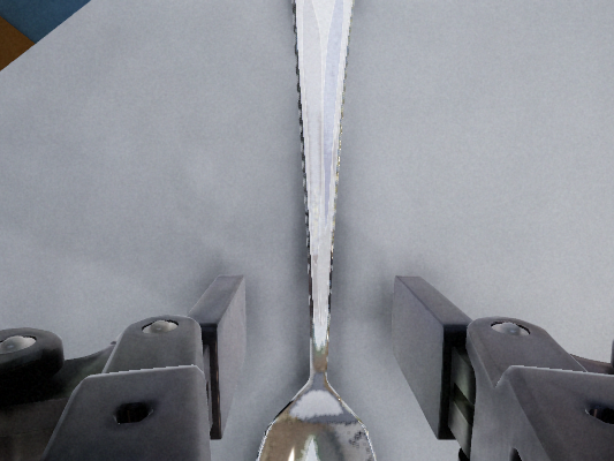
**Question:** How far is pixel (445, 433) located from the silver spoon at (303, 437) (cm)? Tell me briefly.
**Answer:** They're about 5.9 cm apart.

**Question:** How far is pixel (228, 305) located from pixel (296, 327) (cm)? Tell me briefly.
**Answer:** They're about 4.0 cm apart.

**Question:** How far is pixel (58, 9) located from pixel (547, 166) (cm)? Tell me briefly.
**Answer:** They're about 31.2 cm apart.

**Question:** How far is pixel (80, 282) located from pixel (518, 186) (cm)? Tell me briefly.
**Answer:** They're about 12.4 cm apart.

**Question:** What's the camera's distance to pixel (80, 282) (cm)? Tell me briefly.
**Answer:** Roughly 11.4 cm from the viewpoint.

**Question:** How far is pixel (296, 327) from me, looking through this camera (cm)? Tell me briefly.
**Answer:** Depth: 11.8 cm.

